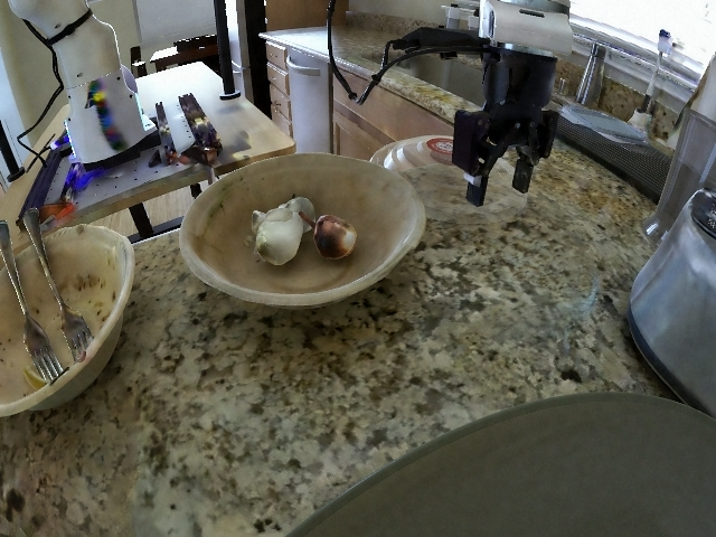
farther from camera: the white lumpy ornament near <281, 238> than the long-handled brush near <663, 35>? No.
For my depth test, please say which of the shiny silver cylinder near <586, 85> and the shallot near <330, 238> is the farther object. The shiny silver cylinder.
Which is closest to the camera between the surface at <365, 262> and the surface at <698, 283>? The surface at <698, 283>.
